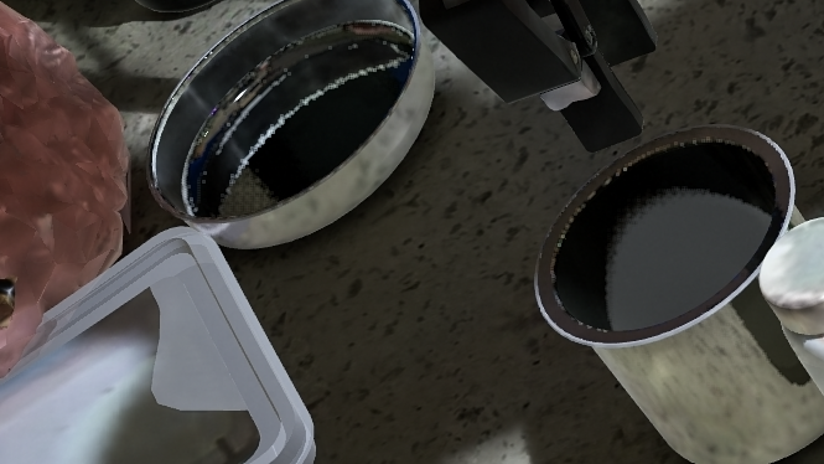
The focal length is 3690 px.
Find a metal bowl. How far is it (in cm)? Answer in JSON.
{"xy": [248, 176], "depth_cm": 155.4}
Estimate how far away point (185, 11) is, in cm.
166.5
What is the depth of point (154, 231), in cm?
156.2
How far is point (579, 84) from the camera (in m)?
1.217
